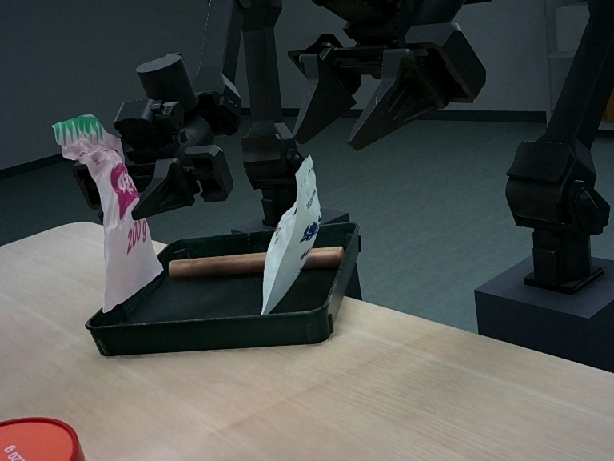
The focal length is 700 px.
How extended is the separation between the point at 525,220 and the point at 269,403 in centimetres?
35.0

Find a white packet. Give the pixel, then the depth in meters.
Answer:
(291, 245), 0.746 meters

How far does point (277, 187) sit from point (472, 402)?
605 millimetres

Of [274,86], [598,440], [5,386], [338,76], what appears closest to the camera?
[598,440]

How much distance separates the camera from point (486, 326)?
79.7 cm

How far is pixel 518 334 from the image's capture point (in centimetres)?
76.4

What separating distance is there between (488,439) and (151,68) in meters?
0.561

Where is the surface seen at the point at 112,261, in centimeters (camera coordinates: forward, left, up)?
(73.5, 20.1, -3.2)

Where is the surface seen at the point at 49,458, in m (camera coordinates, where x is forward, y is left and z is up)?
(0.439, 0.159, -0.140)

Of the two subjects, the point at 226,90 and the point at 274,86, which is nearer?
the point at 226,90

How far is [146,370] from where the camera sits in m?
0.744

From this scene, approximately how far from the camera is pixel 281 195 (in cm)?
111.7

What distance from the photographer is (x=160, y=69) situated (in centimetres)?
82.3

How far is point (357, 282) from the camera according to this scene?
46.58 inches

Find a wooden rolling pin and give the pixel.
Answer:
(177,270)

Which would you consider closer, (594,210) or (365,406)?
(365,406)

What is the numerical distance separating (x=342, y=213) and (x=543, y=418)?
2.100 ft

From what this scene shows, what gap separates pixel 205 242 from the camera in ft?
3.343

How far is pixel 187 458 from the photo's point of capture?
582 millimetres
